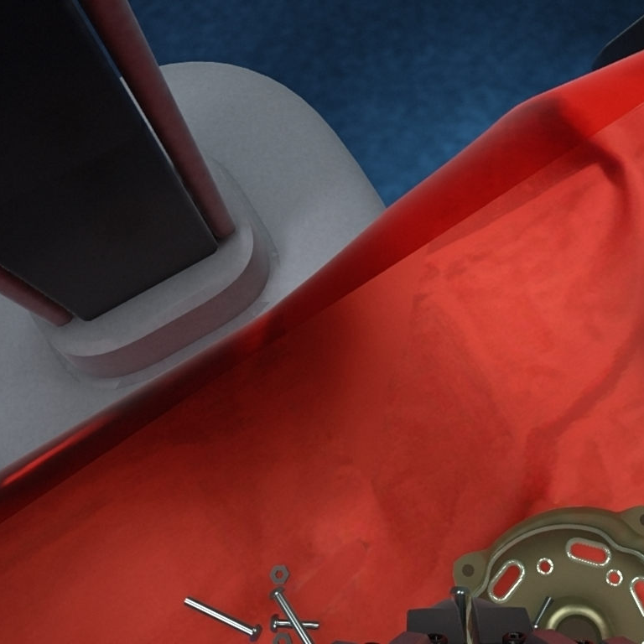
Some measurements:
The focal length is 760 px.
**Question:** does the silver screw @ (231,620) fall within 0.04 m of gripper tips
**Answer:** Nope

